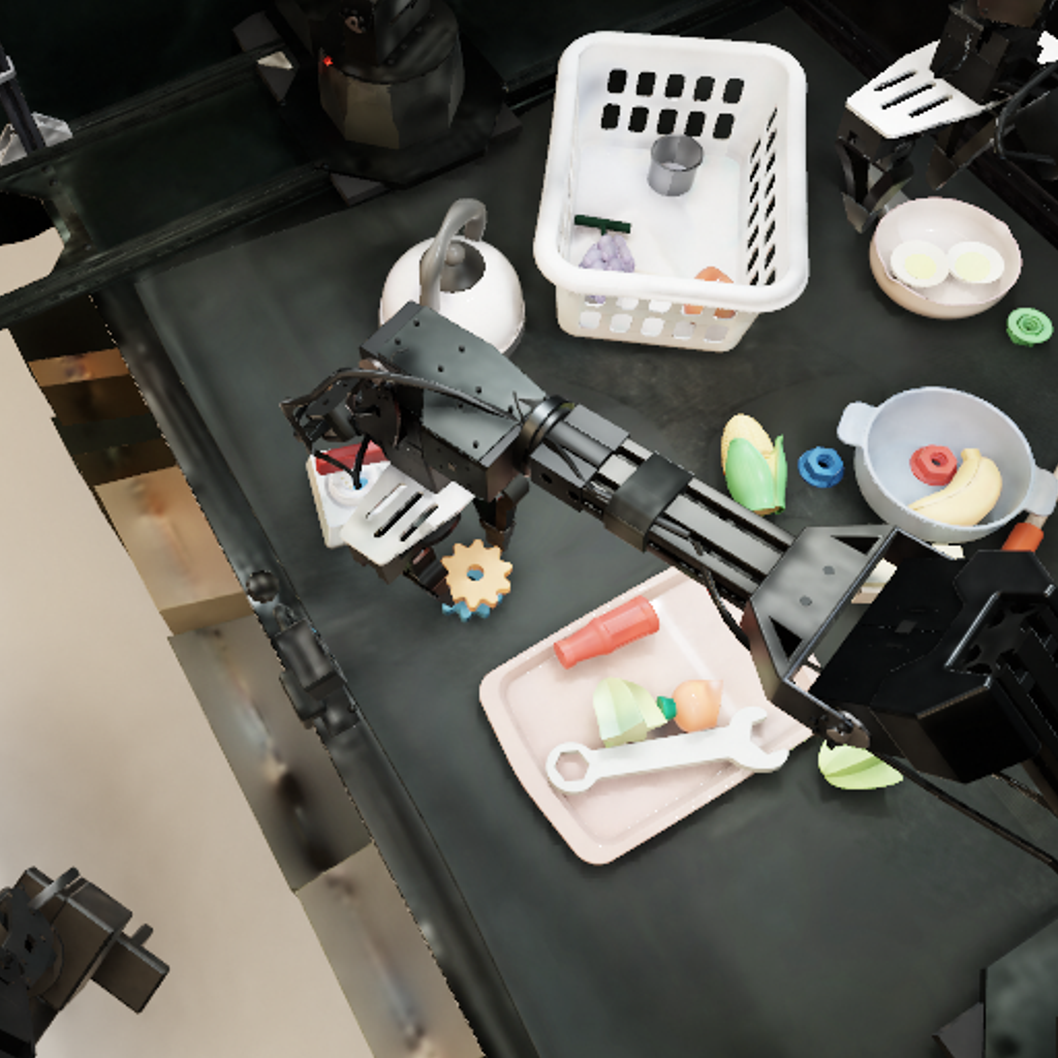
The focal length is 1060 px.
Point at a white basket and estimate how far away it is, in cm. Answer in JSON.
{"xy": [658, 296], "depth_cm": 78.3}
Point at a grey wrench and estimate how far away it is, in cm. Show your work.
Location: (755, 759)
Opposite edges: (546, 765), (749, 740)
Size in the image = sqrt((749 - 546)^2 + (765 - 740)^2) = 205 px
Actual size ≈ 13.9 cm
Distance = focal length * actual size / size in the image = 1060 * 13.9 / 205 = 71.9 cm
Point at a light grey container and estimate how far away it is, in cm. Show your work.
Location: (935, 418)
Opposite edges: (859, 489), (1023, 436)
Size in the image = sqrt((1023 - 859)^2 + (489 - 436)^2) = 172 px
Actual size ≈ 12.5 cm
Distance = focal length * actual size / size in the image = 1060 * 12.5 / 172 = 77.0 cm
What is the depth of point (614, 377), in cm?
87.8
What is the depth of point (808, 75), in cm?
102.8
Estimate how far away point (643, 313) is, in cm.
83.7
